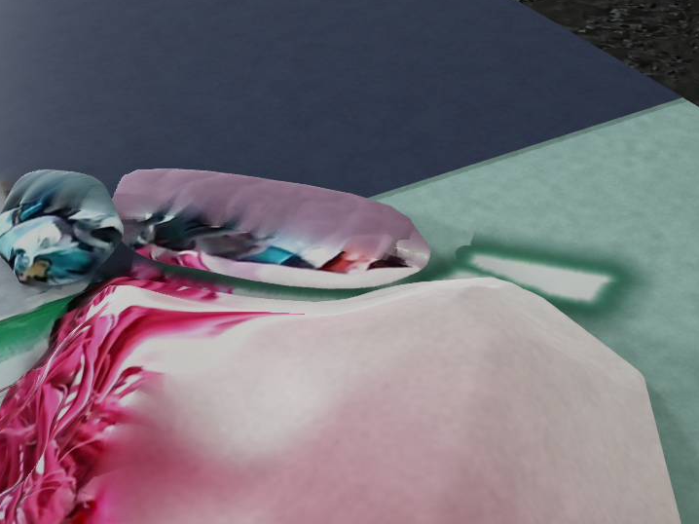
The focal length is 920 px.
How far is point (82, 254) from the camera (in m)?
0.500
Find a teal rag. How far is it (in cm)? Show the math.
Position in the image: (79, 233)
Opposite edges: (7, 264), (105, 186)
Apparent size = sqrt((105 - 7)^2 + (264 - 186)^2) = 125 px
Physical size: about 6.9 cm
Depth = focal length * physical size / apparent size = 920 * 6.9 / 125 = 50.8 cm
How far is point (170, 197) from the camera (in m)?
0.544
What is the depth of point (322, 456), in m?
0.335
